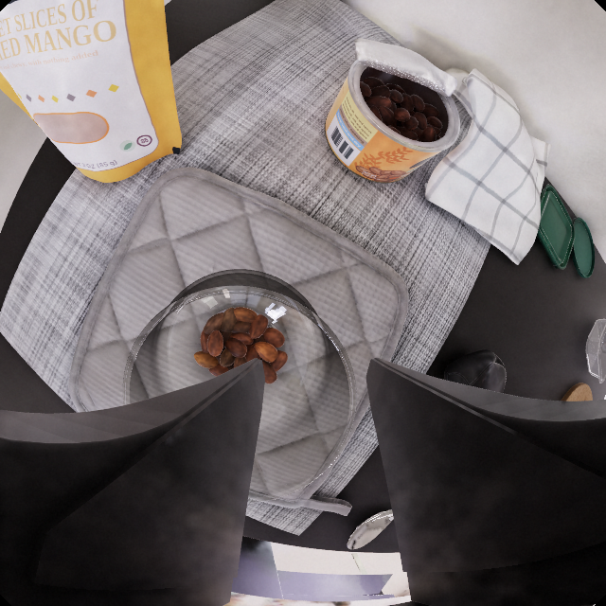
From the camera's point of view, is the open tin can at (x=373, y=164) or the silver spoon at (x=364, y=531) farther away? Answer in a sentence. The silver spoon is further away.
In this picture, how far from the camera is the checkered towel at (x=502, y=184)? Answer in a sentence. I'd say 19.6 cm.
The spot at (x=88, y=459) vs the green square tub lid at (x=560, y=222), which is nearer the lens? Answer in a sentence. The spot at (x=88, y=459) is nearer.
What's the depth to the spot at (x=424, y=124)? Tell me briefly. Roughly 17.0 cm from the viewpoint.
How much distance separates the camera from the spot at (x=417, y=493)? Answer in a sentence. I'd estimate 5.2 cm.
